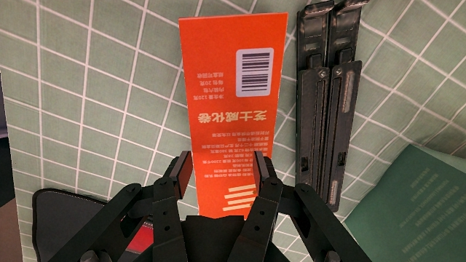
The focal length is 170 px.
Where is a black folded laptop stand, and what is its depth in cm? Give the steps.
Pixel: (322, 112)
Opposite edges: (295, 99), (355, 106)
Span in pixels = √((355 - 295)² + (106 - 99)²) = 60 px
True span ≈ 6.5 cm
Distance from the camera = focal length · true span / span in pixels = 170 · 6.5 / 60 = 18.4 cm
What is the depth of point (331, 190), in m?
0.243
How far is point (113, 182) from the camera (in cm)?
25.8
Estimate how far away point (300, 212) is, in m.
0.109
